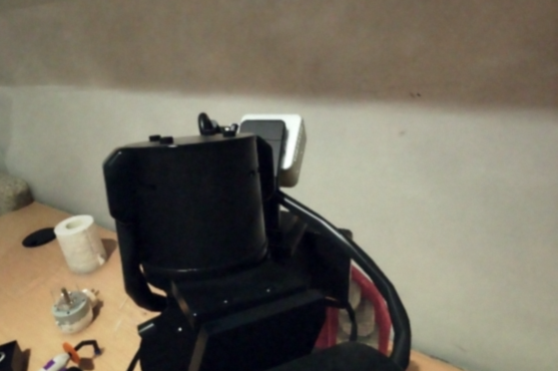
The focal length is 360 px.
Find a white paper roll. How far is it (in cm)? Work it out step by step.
Location: (86, 256)
Edges: (71, 217), (90, 271)
Size in the image = sqrt((90 - 71)**2 + (271 - 217)**2) = 57 px
Physical size ~ 12.2 cm
Distance = focal length * physical size / size in the image = 360 * 12.2 / 57 = 77.1 cm
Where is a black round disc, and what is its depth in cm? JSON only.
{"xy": [41, 233], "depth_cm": 90.1}
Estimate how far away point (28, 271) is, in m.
0.77
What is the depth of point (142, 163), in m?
0.13
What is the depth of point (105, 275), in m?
0.73
